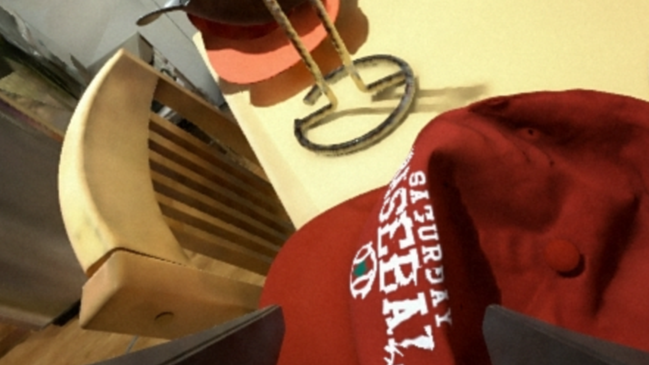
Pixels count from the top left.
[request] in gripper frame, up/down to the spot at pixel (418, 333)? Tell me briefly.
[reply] The spot at pixel (418, 333) is 33 millimeters down.
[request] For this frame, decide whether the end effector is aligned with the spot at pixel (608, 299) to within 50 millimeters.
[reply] no
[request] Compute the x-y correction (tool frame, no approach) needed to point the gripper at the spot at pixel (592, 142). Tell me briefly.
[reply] That's 106 millimeters right and 21 millimeters up.
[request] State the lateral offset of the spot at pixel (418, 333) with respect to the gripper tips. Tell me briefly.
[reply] Best guess: 15 millimeters right.
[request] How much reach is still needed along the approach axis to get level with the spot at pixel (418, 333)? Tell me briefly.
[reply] 17 millimeters ahead.
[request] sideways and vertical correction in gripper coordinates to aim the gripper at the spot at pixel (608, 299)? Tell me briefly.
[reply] It's 109 millimeters right and 42 millimeters down.
